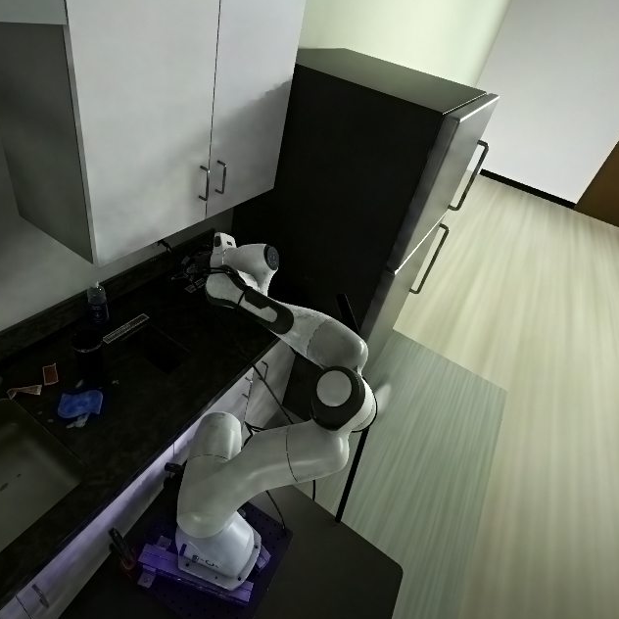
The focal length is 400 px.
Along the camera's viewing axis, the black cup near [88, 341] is 1.26 meters out.
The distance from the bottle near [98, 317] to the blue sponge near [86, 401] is 0.34 meters.
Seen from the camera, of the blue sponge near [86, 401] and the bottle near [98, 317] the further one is the bottle.
